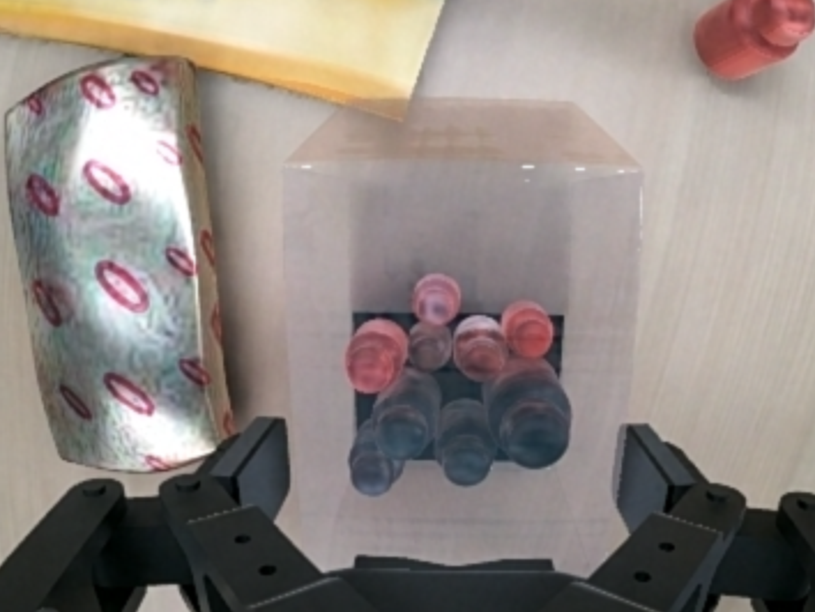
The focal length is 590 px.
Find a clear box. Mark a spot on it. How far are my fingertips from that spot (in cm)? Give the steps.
Where the fingertips would meet: at (452, 448), depth ~ 15.3 cm
Clear box: at (447, 300), depth ~ 12.8 cm
Forward = object depth - fingertip depth = 12.8 - 15.3 = -2.5 cm
Right of the fingertips ~ -0.2 cm
Down from the fingertips ~ -3.8 cm
Total distance = sqrt(forward**2 + right**2 + down**2) = sqrt((-2.5)**2 + (-0.2)**2 + (-3.8)**2) = 4.6 cm
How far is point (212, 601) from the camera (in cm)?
8.2
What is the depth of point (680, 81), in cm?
19.1
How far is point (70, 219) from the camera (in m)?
0.177
